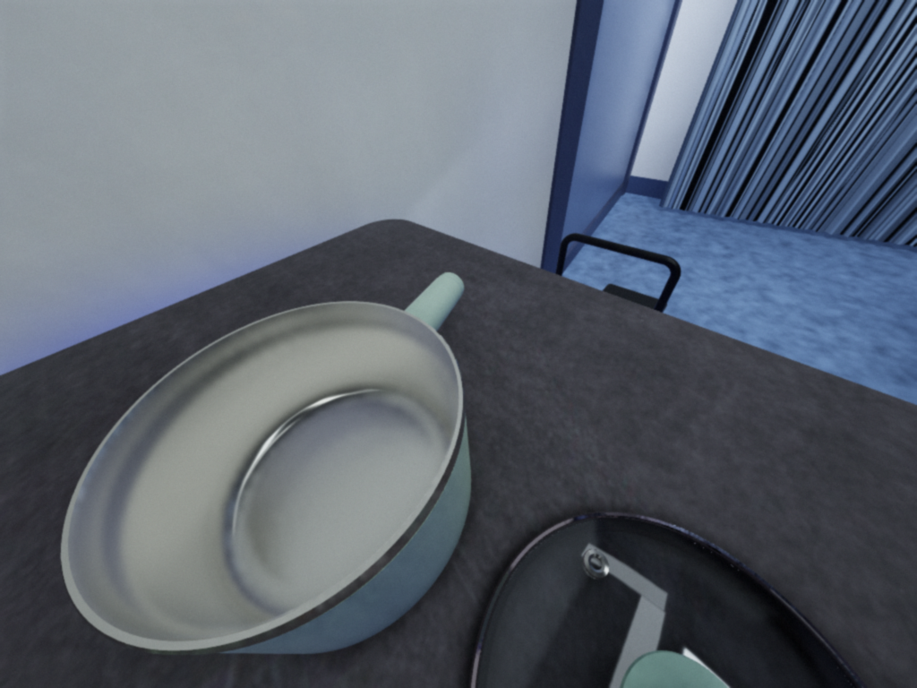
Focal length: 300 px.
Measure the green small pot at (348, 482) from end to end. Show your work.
Actual span ≈ 15.7 cm
Opposite edges: (82, 474), (470, 459)
Apparent span = √((470 - 82)² + (474 - 459)²) = 388 px
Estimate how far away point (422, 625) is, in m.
0.15
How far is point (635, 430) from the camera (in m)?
0.21
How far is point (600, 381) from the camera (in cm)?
24.3
